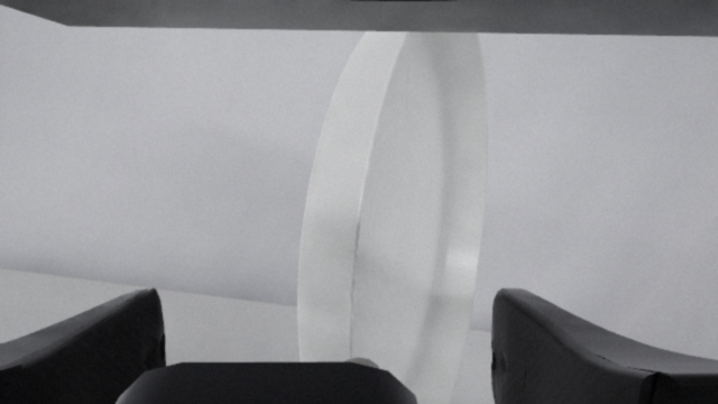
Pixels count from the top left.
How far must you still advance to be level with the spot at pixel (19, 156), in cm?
31.3
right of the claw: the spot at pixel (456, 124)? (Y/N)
Y
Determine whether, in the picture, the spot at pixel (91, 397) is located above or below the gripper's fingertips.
below
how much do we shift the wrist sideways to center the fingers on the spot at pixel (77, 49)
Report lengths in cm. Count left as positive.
17.5
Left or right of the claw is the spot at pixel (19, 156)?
left
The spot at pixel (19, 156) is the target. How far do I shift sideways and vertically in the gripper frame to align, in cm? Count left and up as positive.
(22.7, -2.2)
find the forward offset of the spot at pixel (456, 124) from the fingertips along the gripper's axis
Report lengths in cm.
18.8
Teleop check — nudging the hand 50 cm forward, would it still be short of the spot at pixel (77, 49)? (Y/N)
N
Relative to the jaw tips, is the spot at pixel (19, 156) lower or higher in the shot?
higher
